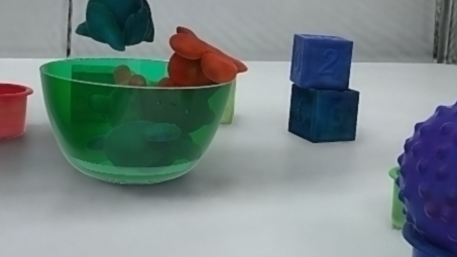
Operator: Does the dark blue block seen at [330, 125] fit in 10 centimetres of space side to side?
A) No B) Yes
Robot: B
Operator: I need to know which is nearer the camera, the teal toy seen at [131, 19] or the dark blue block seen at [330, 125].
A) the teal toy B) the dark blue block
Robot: A
